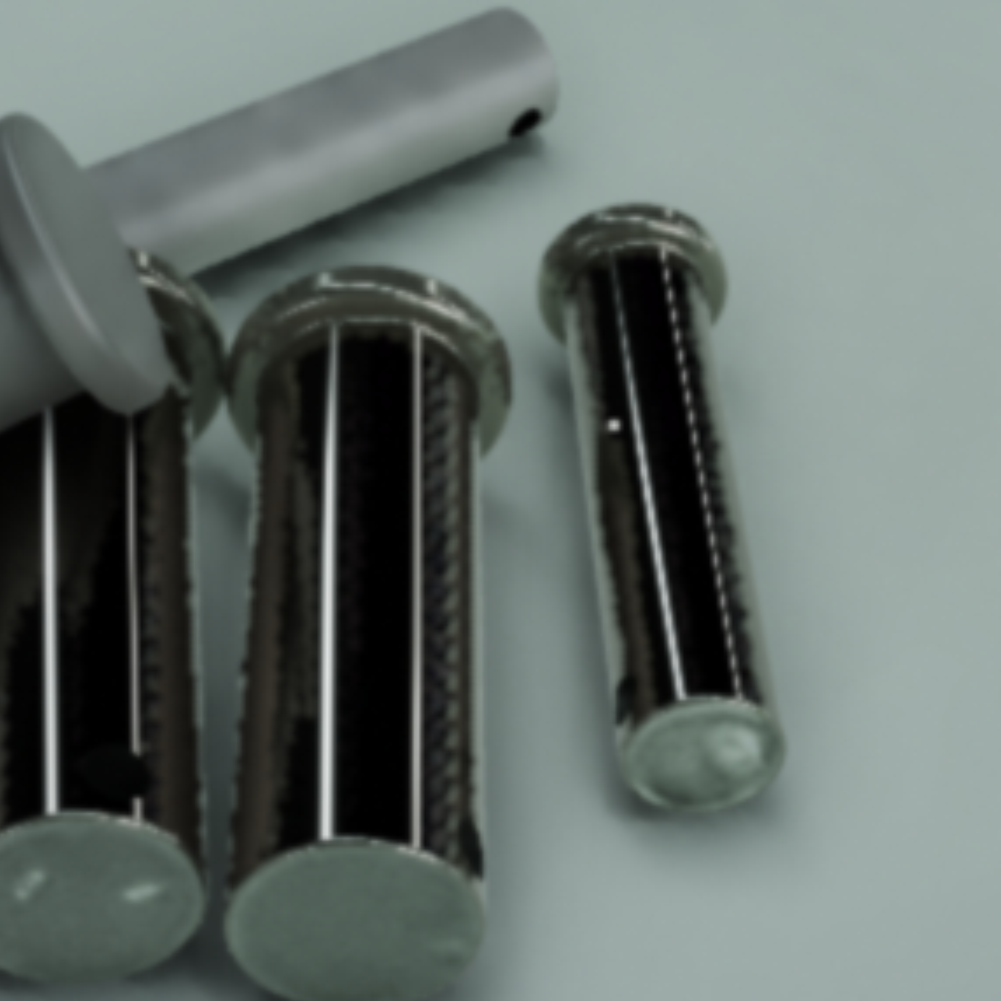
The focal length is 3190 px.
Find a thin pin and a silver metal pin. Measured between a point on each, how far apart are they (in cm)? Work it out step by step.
Thin pin: pixel (502, 92), depth ≈ 33.1 cm
Silver metal pin: pixel (649, 302), depth ≈ 29.2 cm
Gap in the image plane ≈ 2.7 cm
Depth gap = 33.1 − 29.2 = 3.9 cm
Distance = √(gap in the image plane² + depth gap²) = √(2.7² + 3.9²) = 4.7 cm
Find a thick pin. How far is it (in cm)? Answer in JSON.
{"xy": [33, 316], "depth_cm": 25.5}
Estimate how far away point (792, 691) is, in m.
0.275
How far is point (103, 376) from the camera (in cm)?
25.5
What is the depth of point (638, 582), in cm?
26.6
